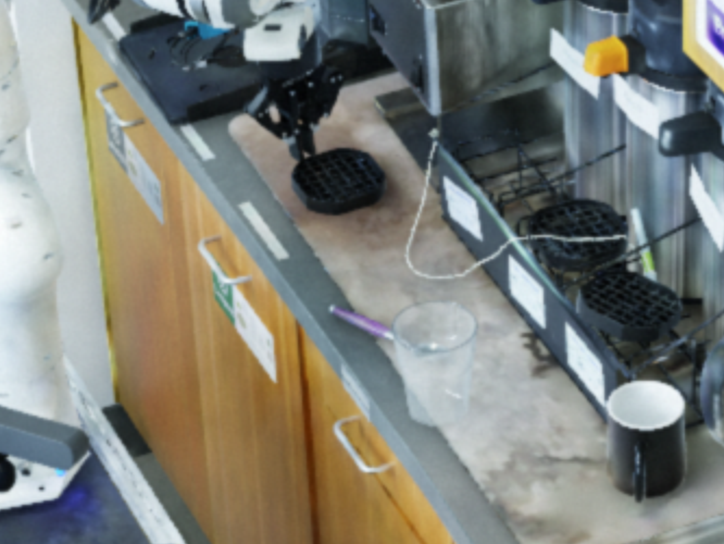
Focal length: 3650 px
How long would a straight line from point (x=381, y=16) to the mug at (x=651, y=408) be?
My estimate is 0.70 m.
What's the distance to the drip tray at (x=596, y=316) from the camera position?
The drip tray at (x=596, y=316) sits about 3.96 m away.
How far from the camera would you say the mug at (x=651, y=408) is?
It's roughly 3.93 m from the lens.
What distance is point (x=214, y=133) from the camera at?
Close to 4.51 m.
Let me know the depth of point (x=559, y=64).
Around 4.23 m.
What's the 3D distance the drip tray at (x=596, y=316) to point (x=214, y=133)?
They're about 0.74 m apart.
